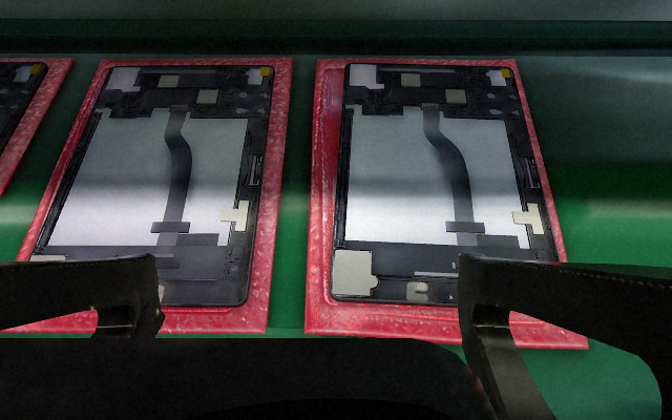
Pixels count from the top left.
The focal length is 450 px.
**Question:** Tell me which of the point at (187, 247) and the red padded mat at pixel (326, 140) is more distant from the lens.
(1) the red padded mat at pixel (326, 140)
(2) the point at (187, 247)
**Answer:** (1) the red padded mat at pixel (326, 140)

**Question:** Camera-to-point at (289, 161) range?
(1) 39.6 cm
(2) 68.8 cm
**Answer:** (1) 39.6 cm

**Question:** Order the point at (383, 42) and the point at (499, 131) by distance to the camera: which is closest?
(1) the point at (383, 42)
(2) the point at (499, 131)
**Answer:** (2) the point at (499, 131)

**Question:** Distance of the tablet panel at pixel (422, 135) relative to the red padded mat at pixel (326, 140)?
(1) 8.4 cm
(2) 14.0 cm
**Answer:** (1) 8.4 cm

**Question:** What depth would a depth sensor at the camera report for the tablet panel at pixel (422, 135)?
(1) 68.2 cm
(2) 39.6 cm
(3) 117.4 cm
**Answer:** (2) 39.6 cm

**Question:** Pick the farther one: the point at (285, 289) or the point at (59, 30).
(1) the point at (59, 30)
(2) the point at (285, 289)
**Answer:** (1) the point at (59, 30)

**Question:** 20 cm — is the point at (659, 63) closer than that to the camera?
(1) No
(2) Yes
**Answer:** (1) No

